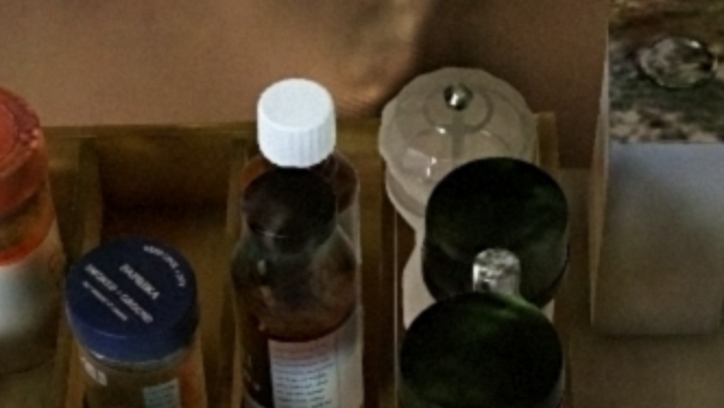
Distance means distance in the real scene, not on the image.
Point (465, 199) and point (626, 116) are 96 mm apart.
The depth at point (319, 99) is 933 mm.
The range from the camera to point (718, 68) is 996 mm.
